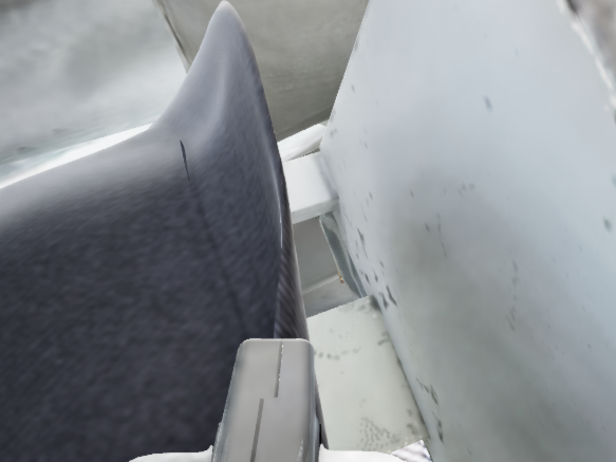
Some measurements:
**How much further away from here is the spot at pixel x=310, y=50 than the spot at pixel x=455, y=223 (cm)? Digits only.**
20.2

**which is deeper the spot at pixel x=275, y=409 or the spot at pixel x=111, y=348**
spot at pixel x=111, y=348

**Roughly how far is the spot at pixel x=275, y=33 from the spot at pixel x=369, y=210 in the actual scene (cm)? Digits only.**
14.9

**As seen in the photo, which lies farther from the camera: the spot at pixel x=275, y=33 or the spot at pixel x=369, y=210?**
spot at pixel x=275, y=33

